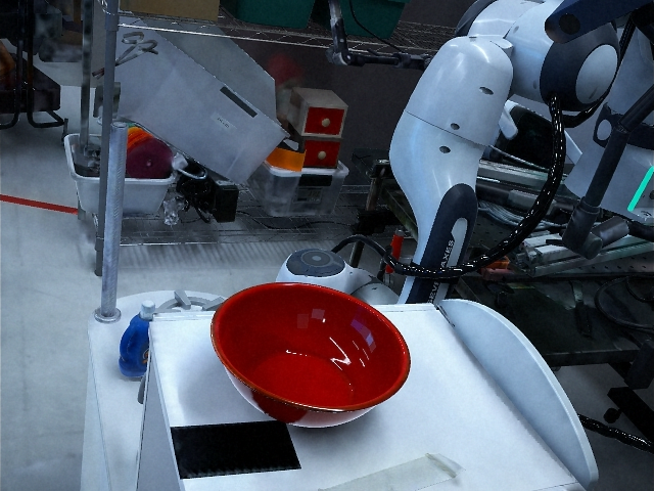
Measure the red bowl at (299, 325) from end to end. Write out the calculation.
True size ≈ 15.4 cm
Endpoints: (216, 354), (409, 354)
Size in the image = 409 - 216 = 193 px
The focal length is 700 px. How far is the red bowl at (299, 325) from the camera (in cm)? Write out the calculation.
Depth = focal length · true size / size in the image = 700 · 15.4 / 193 = 55.9 cm
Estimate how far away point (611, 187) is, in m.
1.086
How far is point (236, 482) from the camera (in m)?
0.480
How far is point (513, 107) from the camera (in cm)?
123.7
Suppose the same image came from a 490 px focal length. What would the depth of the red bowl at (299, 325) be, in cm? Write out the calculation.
Depth = focal length · true size / size in the image = 490 · 15.4 / 193 = 39.1 cm
